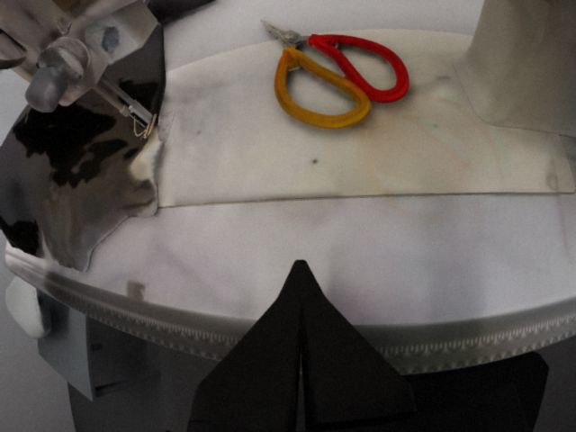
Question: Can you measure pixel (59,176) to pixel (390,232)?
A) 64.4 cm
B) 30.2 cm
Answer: B)

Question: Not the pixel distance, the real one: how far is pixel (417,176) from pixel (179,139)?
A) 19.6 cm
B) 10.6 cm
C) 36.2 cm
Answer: A)

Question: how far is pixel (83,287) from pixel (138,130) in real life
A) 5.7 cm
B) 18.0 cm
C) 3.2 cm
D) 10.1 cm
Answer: B)

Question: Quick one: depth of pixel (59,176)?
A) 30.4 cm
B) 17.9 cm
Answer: B)

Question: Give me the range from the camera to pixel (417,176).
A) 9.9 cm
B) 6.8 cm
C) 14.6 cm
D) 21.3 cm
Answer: C)

